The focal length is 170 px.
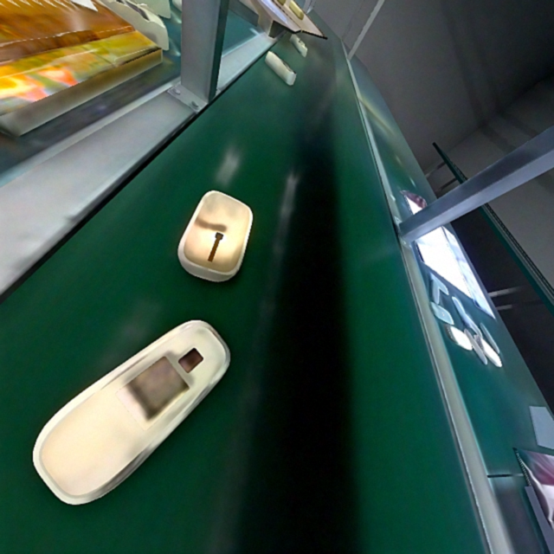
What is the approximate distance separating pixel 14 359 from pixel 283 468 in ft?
0.515

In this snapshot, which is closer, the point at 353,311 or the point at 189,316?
the point at 189,316

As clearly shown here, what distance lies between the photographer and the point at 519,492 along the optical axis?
0.209 meters

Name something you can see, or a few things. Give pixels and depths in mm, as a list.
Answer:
- grey metal rail [137, 140]: 153 mm
- paper [444, 263]: 424 mm
- grey metal post [208, 48]: 186 mm

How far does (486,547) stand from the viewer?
6.22 inches

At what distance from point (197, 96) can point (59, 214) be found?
22.7 cm

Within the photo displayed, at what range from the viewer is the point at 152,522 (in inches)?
3.16

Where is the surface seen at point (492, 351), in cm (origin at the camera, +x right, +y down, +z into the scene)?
(42.2, 14.6, 33.4)

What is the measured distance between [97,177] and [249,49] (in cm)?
51.7

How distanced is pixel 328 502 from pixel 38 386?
0.182 metres

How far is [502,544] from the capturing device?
164mm

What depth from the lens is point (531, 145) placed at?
0.236m

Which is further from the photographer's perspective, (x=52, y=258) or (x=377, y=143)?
(x=377, y=143)

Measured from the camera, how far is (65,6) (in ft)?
0.513

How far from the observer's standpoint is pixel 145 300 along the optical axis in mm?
113

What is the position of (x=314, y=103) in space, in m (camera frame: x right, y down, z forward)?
(0.104, -0.481, 0.475)

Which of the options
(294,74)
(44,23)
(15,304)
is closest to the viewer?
(15,304)

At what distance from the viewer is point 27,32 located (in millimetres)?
128
